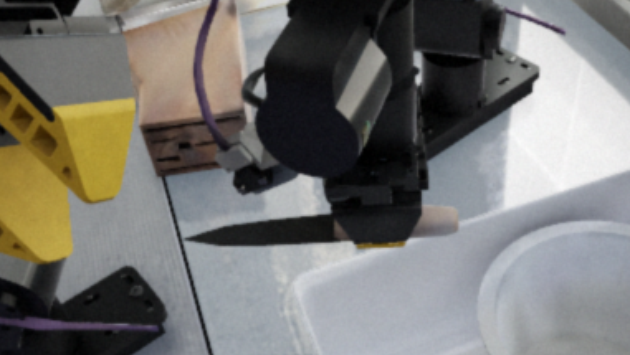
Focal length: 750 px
Q: distance between pixel 430,154 and the small black knife at 324,233? (in centimeters) No need to be exact.
22 centimeters.

Q: distance between pixel 348,52 and pixel 298,218? (in centimeters) No need to be exact.
23 centimeters.

Q: distance between pixel 473,301 and pixel 119,132? (in centimeters) No need to be exact.
55 centimeters.

Q: distance between pixel 491,238 and pixel 195,151? (in centimeters) No need to be exact.
30 centimeters.

